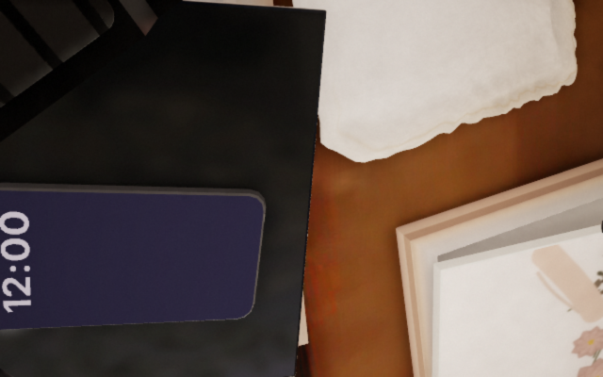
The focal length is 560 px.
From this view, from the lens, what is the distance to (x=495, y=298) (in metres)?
0.39

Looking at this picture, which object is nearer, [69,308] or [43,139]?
[43,139]

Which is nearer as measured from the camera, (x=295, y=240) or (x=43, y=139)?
(x=43, y=139)

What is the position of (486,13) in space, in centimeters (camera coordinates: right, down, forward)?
(11.4, -10.7, 34.5)

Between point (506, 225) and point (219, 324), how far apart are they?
0.21 meters

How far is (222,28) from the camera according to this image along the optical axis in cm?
24.7

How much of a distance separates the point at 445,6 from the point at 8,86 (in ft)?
1.09

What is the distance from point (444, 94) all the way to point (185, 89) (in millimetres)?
176

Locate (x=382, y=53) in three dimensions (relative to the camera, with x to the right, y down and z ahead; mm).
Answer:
(47, -79, 327)

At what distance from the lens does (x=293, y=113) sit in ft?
0.88

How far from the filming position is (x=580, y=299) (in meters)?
0.42

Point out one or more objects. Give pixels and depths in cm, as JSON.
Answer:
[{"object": "smartphone", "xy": [82, 250], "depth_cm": 25.5}]

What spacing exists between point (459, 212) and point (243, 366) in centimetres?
18.0

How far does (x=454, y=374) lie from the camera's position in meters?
0.41

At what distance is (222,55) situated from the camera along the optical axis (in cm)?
25.1

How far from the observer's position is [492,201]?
39.4 cm

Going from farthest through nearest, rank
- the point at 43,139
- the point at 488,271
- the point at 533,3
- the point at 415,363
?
the point at 415,363 > the point at 488,271 > the point at 533,3 > the point at 43,139

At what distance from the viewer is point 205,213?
0.873 ft
